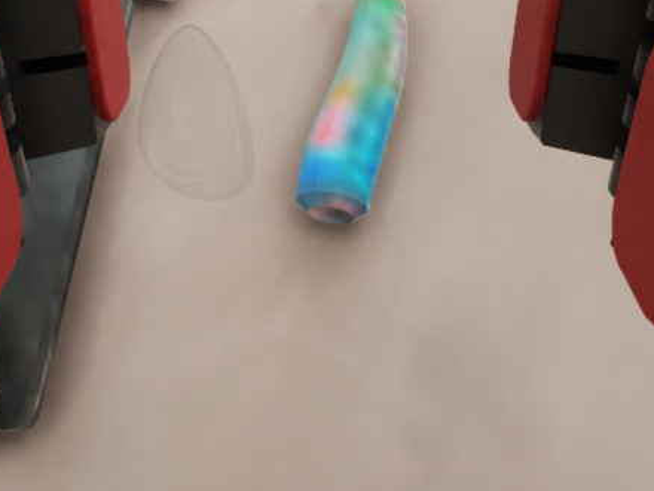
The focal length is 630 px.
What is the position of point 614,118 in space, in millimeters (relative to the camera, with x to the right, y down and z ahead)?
(57, -26, 125)

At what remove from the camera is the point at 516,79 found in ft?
0.49

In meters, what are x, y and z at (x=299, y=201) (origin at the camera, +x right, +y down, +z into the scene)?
(-0.008, -0.014, 0.190)

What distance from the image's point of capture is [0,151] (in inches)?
3.41

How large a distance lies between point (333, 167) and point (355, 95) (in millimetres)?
27

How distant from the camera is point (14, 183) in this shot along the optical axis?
0.09 meters

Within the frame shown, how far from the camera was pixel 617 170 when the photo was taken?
11.7 centimetres

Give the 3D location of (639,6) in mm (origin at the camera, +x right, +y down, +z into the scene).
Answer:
(58, -44, 114)

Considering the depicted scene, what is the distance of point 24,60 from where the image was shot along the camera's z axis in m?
0.12

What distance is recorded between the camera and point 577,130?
0.13 m

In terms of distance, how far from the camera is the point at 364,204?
188mm

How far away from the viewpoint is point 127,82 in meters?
0.15

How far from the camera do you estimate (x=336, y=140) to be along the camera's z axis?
0.19m
